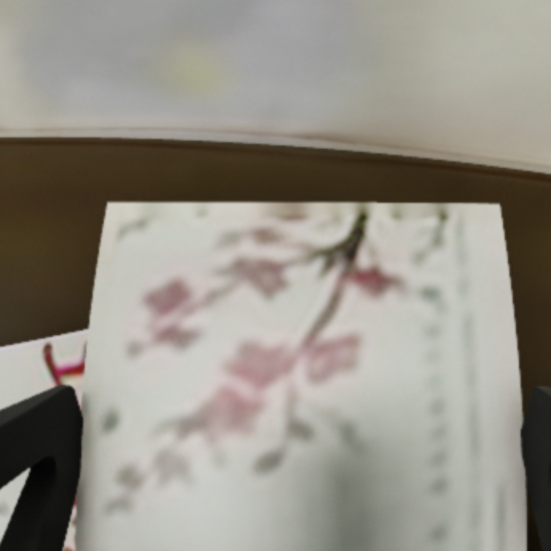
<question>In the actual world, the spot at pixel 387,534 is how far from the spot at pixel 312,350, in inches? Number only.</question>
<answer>1.6</answer>
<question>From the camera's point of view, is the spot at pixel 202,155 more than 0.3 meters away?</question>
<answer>No.</answer>
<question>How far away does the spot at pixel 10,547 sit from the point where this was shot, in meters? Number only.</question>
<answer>0.075</answer>
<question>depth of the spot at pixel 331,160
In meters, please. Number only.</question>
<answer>0.170</answer>
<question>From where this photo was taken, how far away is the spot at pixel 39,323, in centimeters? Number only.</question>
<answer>16.1</answer>
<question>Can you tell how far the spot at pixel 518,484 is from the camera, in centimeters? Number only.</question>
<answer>9.0</answer>
